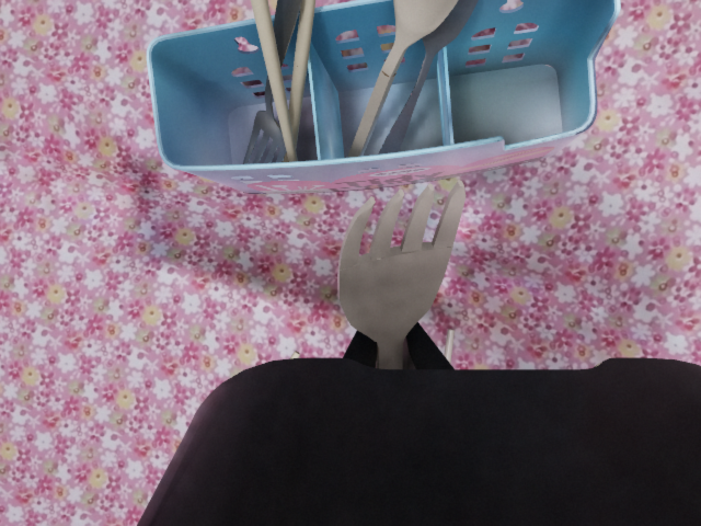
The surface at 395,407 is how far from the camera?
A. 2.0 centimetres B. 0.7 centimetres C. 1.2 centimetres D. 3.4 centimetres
D
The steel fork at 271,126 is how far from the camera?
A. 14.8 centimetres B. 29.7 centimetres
B
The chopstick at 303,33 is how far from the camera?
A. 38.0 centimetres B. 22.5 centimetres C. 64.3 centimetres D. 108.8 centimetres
B
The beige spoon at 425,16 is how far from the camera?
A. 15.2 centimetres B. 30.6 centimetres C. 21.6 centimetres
C
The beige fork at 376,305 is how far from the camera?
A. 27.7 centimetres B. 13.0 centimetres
B
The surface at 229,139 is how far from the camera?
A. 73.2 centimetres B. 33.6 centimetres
B
